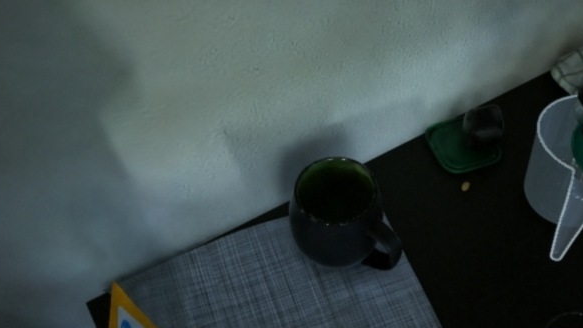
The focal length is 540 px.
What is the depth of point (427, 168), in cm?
71.7
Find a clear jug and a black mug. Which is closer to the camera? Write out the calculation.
Clear jug: pixel (575, 196), depth ≈ 57.4 cm
Black mug: pixel (325, 218), depth ≈ 65.4 cm
Compare the depths: 57.4 < 65.4
Answer: clear jug
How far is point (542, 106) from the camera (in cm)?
79.0
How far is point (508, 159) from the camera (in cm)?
73.1
